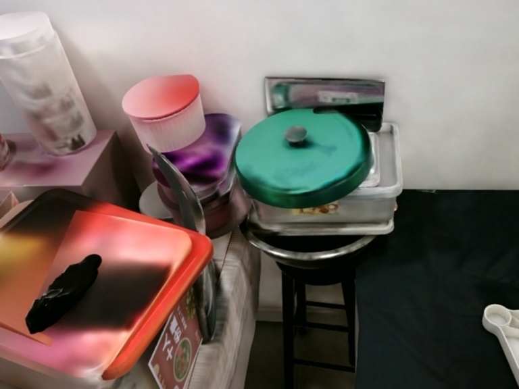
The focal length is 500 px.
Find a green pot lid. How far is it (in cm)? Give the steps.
Location: (279, 173)
Edges: (233, 158), (372, 158)
Apparent size = 372 − 233 = 139 px
Physical size ≈ 36.3 cm
Distance from the camera = focal length × physical size ÷ apparent size = 500 × 36.3 ÷ 139 = 130.6 cm
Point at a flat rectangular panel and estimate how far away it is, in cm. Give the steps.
Location: (312, 92)
Edges: (266, 102), (383, 106)
Apparent size = √((383 − 266)² + (106 − 102)²) = 117 px
Physical size ≈ 33.3 cm
Distance from the camera = focal length × physical size ÷ apparent size = 500 × 33.3 ÷ 117 = 142.3 cm
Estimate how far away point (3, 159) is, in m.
1.52
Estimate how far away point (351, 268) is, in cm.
145.1
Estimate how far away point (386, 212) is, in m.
1.33
